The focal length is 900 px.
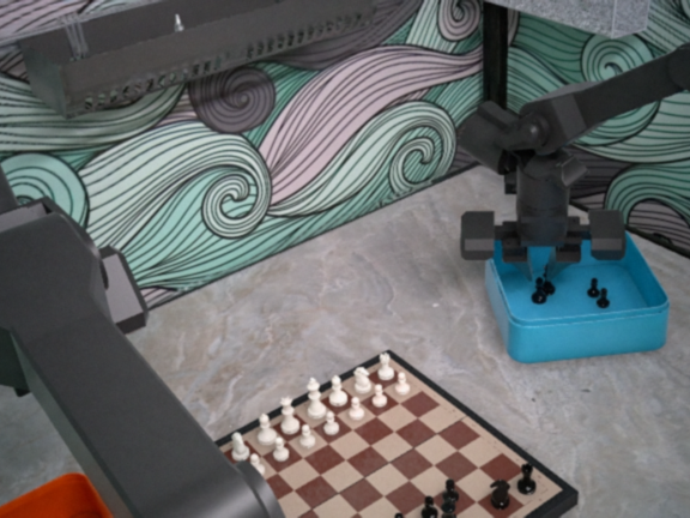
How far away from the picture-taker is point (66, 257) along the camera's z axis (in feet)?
1.376

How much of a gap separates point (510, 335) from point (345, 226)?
1.279 ft

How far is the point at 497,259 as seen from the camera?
46.22 inches

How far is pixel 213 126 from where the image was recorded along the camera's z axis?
1212mm

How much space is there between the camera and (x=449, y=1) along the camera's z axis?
1362mm

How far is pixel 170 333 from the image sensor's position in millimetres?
1149

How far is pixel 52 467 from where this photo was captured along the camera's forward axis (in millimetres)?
964

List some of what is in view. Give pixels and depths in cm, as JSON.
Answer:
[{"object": "white chess king", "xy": [320, 411], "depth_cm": 96.2}]

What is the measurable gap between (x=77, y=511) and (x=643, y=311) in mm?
637

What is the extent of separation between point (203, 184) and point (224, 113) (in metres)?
0.101

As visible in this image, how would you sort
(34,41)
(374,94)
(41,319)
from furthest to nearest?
(374,94) > (34,41) > (41,319)

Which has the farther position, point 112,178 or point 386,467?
point 112,178

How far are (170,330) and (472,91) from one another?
0.643 metres

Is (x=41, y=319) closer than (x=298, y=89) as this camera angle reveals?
Yes

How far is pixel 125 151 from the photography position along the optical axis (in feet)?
3.771

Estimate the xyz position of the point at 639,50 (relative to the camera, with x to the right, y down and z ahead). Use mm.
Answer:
(401, -284, 1228)

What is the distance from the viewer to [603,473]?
88.5 centimetres

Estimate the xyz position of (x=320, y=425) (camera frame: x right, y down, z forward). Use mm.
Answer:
(-26, 176, 956)
